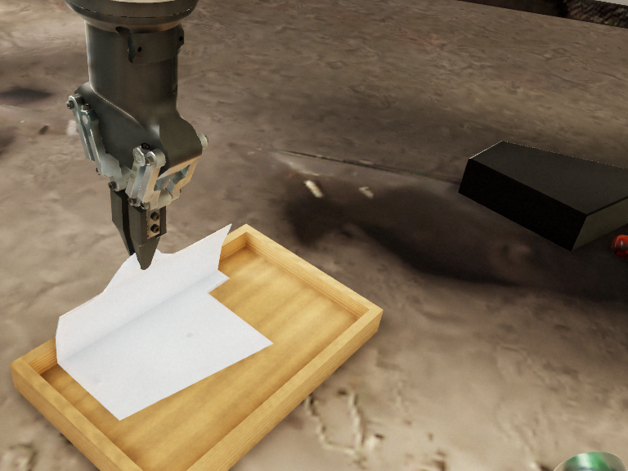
Check the photo: how much farther is the surface at (222,298) than the wooden tray at (239,443)? (in cm) Answer: The surface at (222,298) is 11.8 centimeters farther back.
The white sheet at (126,347): less than 34 centimeters from camera? Yes or no? Answer: No
Distance from the wooden tray at (239,443) to the white sheet at (126,347)? (in cm) Answer: Straight line: 12.0 centimeters.
Could you figure out which of the surface at (120,136) and the surface at (135,342) is farther away? Answer: The surface at (135,342) is the more distant one.
Find the depth of the surface at (132,140). (in cm) Answer: I'd say 38.2 centimeters.
